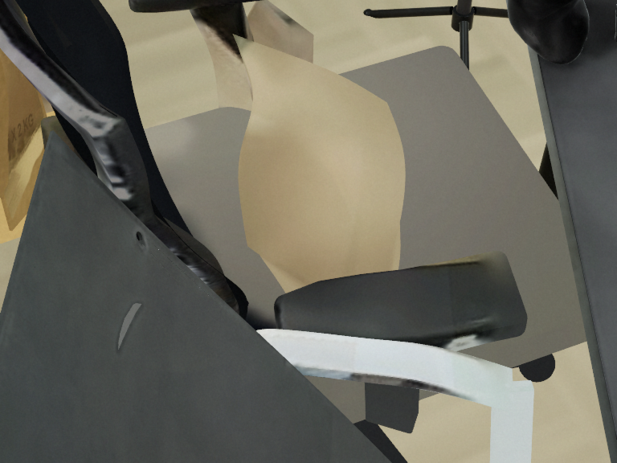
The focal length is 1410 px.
In this image, the surface at 464,35 is behind the surface at 560,88 by roughly 1.05 m.
Relative to the camera, the tan-brown curved sheet at 327,165 sits at a depth of 1.55 m.
The distance between the camera and the surface at 525,227 comes out to 1.67 m.
From the viewpoint of this photo, the surface at 146,444 is 1.02 m away.
Measured point to point, the surface at 146,444 and the tan-brown curved sheet at 327,165 are 0.59 m apart.
From the viewpoint of this photo, the surface at 389,260 is 1.50 m away.
The surface at 382,331 appears at a camera distance of 1.33 m.
